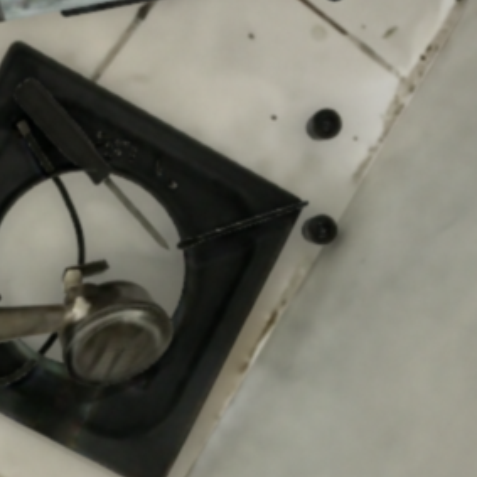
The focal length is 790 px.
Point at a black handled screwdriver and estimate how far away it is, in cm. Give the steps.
Position in the image: (56, 128)
Edges: (21, 84), (168, 250)
Size in the image = sqrt((168 - 21)^2 + (250 - 84)^2) = 222 px
Actual size ≈ 14.1 cm
Distance from the camera = focal length * actual size / size in the image = 790 * 14.1 / 222 = 50.2 cm
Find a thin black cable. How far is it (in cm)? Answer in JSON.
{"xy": [81, 243], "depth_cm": 51.2}
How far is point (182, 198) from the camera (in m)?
0.523
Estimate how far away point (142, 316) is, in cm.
46.9
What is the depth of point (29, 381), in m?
0.514
